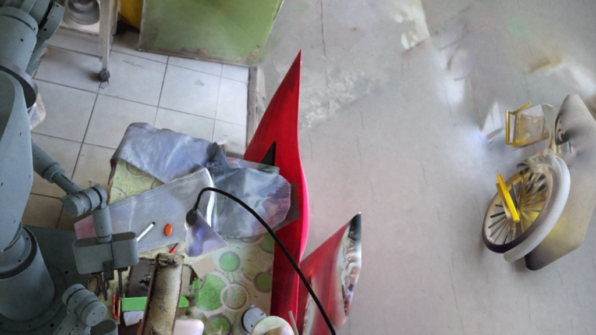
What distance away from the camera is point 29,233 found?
4.494ft

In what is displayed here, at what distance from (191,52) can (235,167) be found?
131.9 centimetres

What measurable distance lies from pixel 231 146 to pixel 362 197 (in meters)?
0.811

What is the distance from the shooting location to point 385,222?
2.864 metres

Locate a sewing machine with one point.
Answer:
(160,274)

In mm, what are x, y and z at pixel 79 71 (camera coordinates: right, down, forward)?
(-1144, -501, 2599)

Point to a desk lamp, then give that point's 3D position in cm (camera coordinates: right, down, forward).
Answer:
(204,241), at (-24.0, 19.1, 127.7)

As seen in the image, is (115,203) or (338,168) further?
(338,168)

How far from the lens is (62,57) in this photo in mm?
2602

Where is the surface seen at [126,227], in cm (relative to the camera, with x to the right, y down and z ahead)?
(-53.3, 18.7, 153.7)

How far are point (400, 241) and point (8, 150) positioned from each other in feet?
7.581

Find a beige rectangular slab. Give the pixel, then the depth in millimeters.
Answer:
[202, 267], 1565 millimeters

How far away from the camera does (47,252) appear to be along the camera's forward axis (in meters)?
1.822

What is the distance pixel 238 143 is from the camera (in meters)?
2.737

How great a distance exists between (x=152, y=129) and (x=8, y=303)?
0.694 m

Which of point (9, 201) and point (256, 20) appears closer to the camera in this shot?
point (9, 201)

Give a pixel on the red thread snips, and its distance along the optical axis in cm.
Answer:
[117,320], 141.3 cm

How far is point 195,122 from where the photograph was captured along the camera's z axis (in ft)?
8.869

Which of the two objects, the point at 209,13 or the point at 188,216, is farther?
the point at 209,13

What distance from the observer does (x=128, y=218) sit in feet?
5.095

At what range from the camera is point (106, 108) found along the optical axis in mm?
2558
